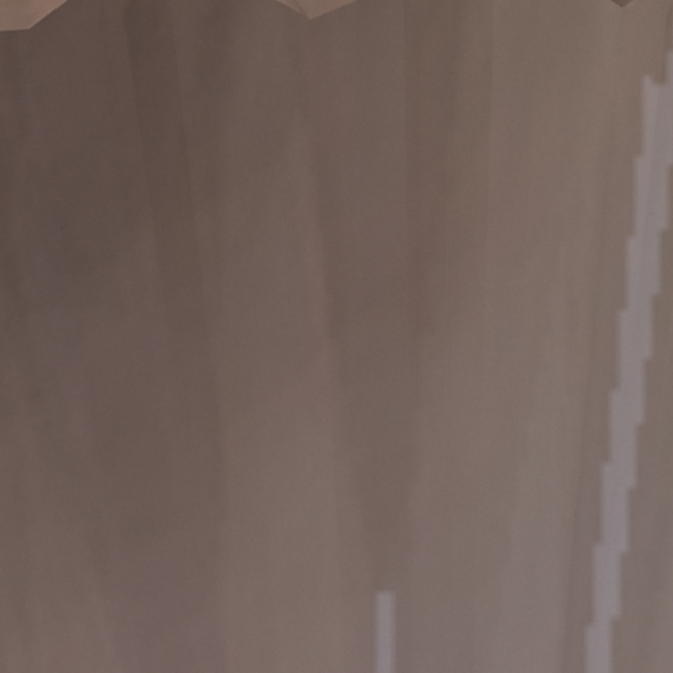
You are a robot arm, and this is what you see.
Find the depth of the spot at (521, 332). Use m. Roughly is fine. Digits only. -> 0.03
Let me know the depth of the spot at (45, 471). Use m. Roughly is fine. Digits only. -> 0.03
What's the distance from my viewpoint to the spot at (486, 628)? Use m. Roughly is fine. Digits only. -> 0.04
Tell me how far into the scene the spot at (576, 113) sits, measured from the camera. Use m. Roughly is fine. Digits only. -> 0.03
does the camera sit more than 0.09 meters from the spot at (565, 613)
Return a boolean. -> false
